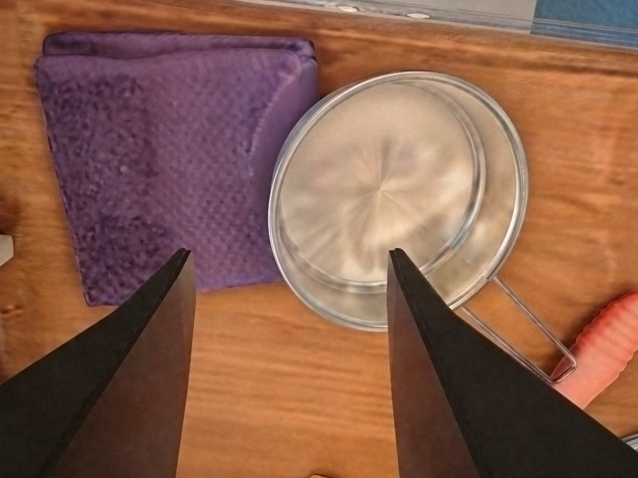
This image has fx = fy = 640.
Prompt: Where along the depth axis is the silver metal pot seen at (371, 170), counting from the camera in centimeters? A rough figure will do. Leave out the unit.
Response: 25

Prompt: From where this photo was taken, how far away is the point at (542, 466) in centimeters? A rough figure will do. Leave out the unit.
Response: 7

Prompt: How far from the camera would you say the point at (215, 41) is in centimeters? A rough figure will do. Leave out the unit.
Response: 23

